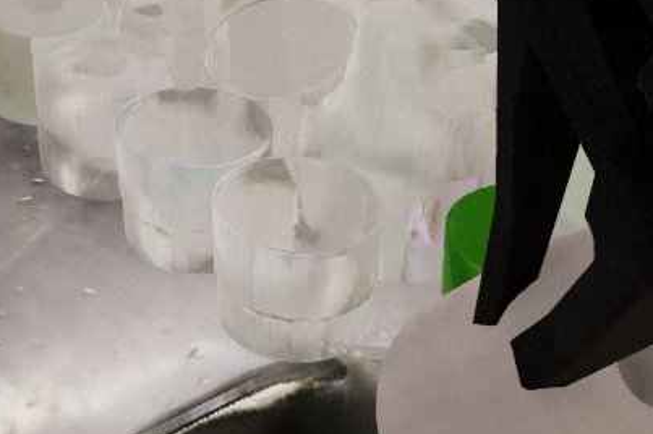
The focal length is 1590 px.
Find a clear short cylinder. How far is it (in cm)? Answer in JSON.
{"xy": [273, 268], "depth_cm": 54.2}
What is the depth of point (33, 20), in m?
0.681
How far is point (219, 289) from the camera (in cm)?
57.6
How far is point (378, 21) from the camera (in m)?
0.563
